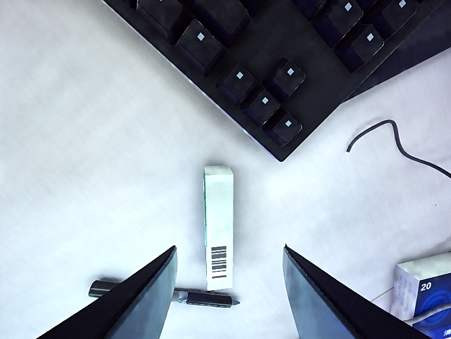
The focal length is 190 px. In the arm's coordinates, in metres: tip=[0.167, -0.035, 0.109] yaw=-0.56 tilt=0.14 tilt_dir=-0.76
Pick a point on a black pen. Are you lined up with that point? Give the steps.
Black pen: pixel (216, 302)
Spot straight below the gripper: (219, 216)
Gap right in the picture ≈ -0.001 m
Gap up in the picture ≈ -0.095 m
Picture right, in the arm's axes = (cos(yaw), sin(yaw)) = (cos(-0.56), sin(-0.56)) = (0.847, -0.531)
Picture up, in the arm's axes = (-sin(yaw), cos(yaw)) = (0.531, 0.847)
Move = gap right × picture right + gap up × picture up = -0.001 × (0.847, -0.531) + (-0.095) × (0.531, 0.847) = (-0.051, -0.080) m
Target = tip + move = (0.167, -0.035) + (-0.051, -0.080) = (0.116, -0.115) m
Distance to move = √((-0.051)² + (-0.080)²) = 0.095 m
Lined up (within 0.02 m)? 0.095 ≥ 0.02, so no
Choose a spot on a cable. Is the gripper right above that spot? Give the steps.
Cable: pixel (426, 313)
Spot straight below the gripper: (219, 216)
Gap right in the picture ≈ 0.210 m
Gap up in the picture ≈ -0.124 m
Picture right, in the arm's axes = (cos(yaw), sin(yaw)) = (cos(-0.56), sin(-0.56)) = (0.847, -0.531)
Picture up, in the arm's axes = (-sin(yaw), cos(yaw)) = (0.531, 0.847)
Move = gap right × picture right + gap up × picture up = 0.210 × (0.847, -0.531) + (-0.124) × (0.531, 0.847) = (0.112, -0.217) m
Target = tip + move = (0.167, -0.035) + (0.112, -0.217) = (0.279, -0.252) m
Distance to move = √(0.112² + (-0.217)²) = 0.244 m
Lined up (within 0.02 m)? 0.244 ≥ 0.02, so no
